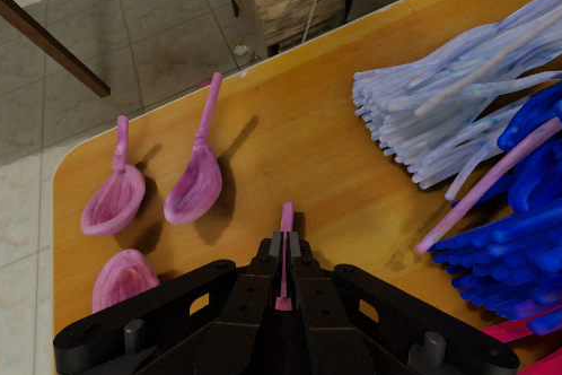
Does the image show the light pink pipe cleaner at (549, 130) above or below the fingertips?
above

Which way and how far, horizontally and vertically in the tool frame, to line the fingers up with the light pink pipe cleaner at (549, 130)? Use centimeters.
15.8 cm to the right, then 7.4 cm up

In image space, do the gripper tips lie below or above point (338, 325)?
above

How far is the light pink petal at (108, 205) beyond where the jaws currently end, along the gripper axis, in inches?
approx. 1.8 in

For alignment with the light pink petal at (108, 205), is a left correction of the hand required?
yes

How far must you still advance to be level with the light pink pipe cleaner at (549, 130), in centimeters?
approx. 0.7 cm

